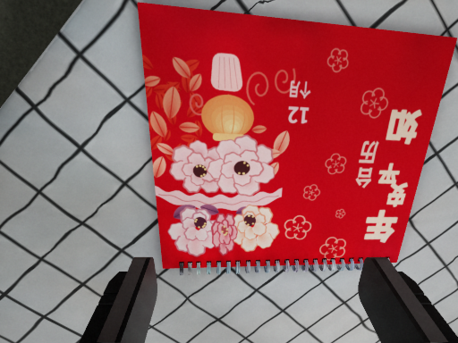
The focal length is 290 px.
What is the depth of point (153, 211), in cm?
22.5
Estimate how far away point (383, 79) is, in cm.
19.6
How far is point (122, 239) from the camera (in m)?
0.23
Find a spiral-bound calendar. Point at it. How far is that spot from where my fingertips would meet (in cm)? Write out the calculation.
Where the fingertips would meet: at (257, 264), depth ≈ 12.4 cm
Spiral-bound calendar: at (234, 188), depth ≈ 21.6 cm
Forward = object depth - fingertip depth = 21.6 - 12.4 = 9.2 cm
Right of the fingertips ≈ -0.8 cm
Down from the fingertips ≈ -2.7 cm
Straight-line distance = √(forward² + right² + down²) = √(9.2² + (-0.8)² + (-2.7)²) = 9.6 cm
